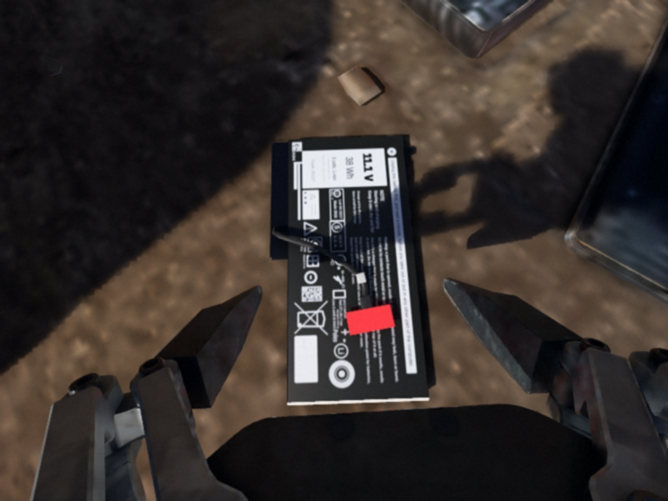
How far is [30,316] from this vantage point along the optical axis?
0.497 ft

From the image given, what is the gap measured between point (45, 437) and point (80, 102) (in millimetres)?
261

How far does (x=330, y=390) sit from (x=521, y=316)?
107 millimetres

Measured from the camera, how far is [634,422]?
0.036 m

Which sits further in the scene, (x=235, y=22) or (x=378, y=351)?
(x=235, y=22)

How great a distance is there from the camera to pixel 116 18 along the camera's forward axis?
7.80 inches

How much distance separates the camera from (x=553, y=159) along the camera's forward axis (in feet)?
0.560

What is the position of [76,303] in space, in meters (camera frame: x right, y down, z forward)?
(-0.174, 0.036, 0.153)

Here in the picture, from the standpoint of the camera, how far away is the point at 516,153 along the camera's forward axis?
0.564 ft

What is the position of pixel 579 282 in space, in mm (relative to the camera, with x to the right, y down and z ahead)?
(167, 22, 154)

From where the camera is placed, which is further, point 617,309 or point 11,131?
point 11,131

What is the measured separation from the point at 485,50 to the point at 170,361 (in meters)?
0.285

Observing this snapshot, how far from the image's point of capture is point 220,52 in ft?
0.626

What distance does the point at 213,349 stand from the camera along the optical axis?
0.074 m

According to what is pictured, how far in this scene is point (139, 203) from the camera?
0.166m

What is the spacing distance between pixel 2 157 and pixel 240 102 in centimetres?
18.6

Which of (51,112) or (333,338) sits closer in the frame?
(333,338)
